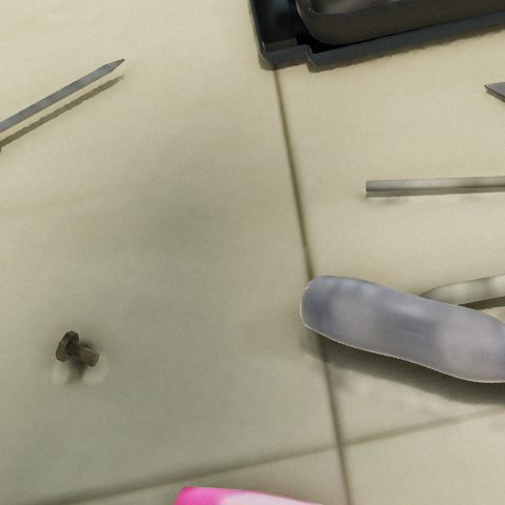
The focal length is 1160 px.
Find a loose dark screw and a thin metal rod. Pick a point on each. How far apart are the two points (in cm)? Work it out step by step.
Loose dark screw: at (80, 352), depth ≈ 31.6 cm
Thin metal rod: at (379, 185), depth ≈ 34.0 cm
Offset across the image ≈ 9.4 cm
Depth offset = 34.0 − 31.6 = 2.4 cm
Distance = √(offset across the image² + depth offset²) = √(9.4² + 2.4²) = 9.7 cm
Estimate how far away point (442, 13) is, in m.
0.37
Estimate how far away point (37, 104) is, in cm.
38.1
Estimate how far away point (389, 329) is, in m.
0.29
